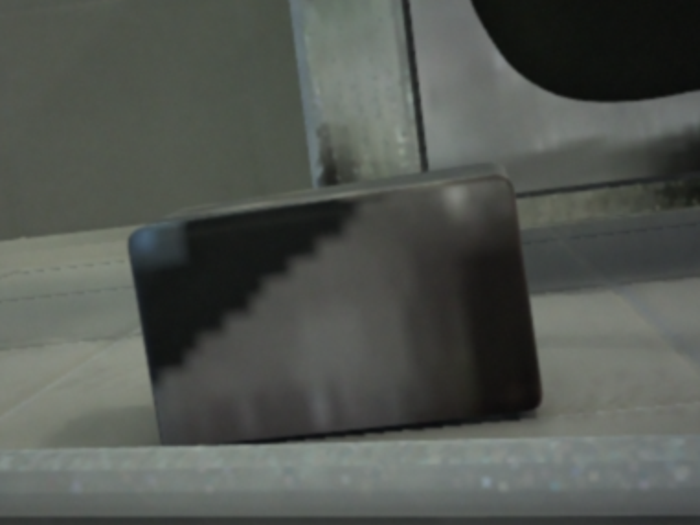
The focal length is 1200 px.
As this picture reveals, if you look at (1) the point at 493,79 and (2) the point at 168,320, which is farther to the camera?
(1) the point at 493,79

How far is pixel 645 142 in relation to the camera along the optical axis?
0.250 m

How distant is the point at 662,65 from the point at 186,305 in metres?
0.135

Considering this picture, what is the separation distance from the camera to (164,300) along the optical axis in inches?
6.12

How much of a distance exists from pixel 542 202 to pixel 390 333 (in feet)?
0.350

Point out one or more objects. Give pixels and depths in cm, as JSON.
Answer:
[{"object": "small dark box", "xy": [280, 268], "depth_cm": 15.4}, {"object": "thin metal bar", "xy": [28, 489], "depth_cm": 12.9}]

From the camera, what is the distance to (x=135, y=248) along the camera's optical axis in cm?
15.5

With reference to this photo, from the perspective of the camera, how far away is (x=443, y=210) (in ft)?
0.499

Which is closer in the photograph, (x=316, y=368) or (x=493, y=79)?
(x=316, y=368)

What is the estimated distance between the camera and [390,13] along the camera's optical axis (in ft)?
0.820

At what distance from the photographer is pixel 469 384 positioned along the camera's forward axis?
0.506 ft

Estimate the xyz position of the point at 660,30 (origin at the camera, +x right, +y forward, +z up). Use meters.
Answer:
(0.064, 0.248, 0.048)

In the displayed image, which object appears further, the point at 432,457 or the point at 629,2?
the point at 629,2

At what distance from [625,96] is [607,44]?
1.1cm

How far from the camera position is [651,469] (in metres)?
0.108

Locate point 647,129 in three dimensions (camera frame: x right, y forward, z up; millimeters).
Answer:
(61, 249, 27)

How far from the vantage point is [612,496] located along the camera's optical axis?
10.9cm

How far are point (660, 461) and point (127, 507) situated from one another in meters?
0.055
